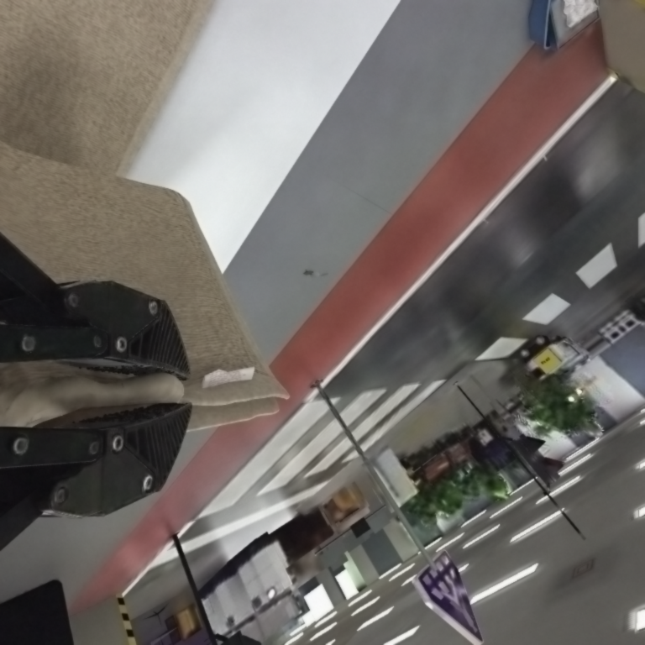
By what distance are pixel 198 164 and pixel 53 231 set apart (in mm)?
264

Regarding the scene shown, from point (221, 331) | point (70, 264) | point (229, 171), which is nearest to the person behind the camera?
point (70, 264)

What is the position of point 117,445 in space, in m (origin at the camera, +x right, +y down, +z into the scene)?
(-0.064, 0.038, 0.124)

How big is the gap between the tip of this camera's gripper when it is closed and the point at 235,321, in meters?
0.09

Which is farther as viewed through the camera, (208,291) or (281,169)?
(281,169)

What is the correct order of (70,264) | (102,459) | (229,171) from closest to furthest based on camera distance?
(102,459) < (70,264) < (229,171)

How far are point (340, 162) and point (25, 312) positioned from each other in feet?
5.59

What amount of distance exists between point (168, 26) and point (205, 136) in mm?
111

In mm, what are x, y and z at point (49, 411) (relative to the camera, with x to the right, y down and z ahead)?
(-92, 30, 135)

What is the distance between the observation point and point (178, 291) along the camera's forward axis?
26.0cm

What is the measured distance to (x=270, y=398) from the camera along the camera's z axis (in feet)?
0.88

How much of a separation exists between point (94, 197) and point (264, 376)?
0.538ft

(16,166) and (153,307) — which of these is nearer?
(153,307)

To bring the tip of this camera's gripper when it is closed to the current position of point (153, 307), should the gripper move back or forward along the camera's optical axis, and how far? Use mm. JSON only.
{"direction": "back", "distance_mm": 48}

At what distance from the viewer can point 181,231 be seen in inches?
11.75

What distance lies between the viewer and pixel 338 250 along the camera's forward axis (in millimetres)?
2121

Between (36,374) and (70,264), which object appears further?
(70,264)

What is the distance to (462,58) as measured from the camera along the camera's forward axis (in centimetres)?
159.7

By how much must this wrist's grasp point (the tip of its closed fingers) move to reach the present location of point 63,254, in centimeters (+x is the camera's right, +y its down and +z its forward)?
(-7.2, -7.1, 2.2)

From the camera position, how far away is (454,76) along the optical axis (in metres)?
1.65

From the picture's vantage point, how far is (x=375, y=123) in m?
1.61

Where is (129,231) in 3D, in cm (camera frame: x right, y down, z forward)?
(-12.8, -6.1, 26.5)

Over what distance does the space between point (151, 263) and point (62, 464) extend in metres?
0.17

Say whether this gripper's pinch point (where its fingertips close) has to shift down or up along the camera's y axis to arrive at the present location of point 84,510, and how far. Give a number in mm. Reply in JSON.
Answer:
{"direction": "down", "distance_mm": 17}

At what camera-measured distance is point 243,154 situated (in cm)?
47.7

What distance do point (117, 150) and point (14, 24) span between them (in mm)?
114

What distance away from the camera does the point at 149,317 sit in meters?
0.15
